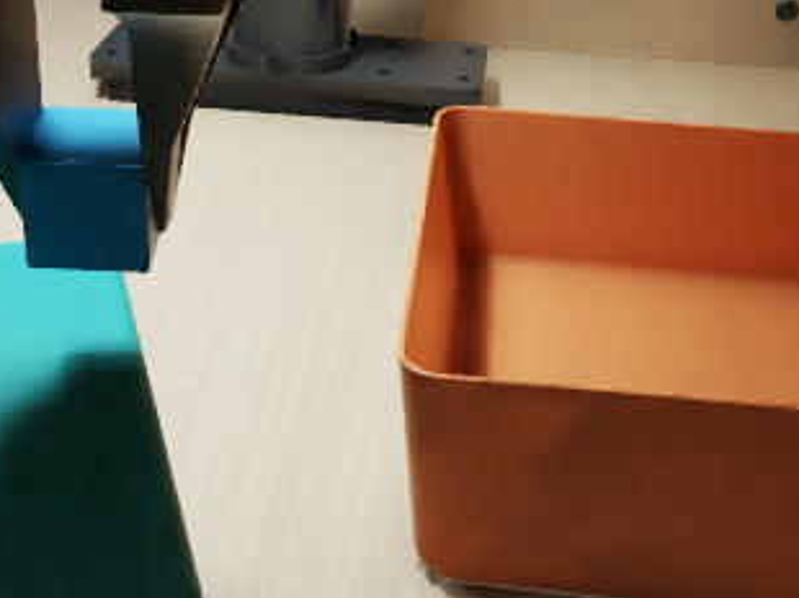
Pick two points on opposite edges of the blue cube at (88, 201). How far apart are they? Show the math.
Actual size ~ 4.0 cm
Edges: (88, 108), (88, 270)
Apparent size = 270 - 108 = 162 px
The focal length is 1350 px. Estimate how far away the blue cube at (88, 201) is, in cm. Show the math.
Depth = focal length * actual size / apparent size = 1350 * 4.0 / 162 = 33.3 cm
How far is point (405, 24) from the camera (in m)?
0.812
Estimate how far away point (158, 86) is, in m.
0.277
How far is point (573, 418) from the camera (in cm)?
34.4
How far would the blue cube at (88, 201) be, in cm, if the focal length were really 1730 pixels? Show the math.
Depth = focal length * actual size / apparent size = 1730 * 4.0 / 162 = 42.7 cm
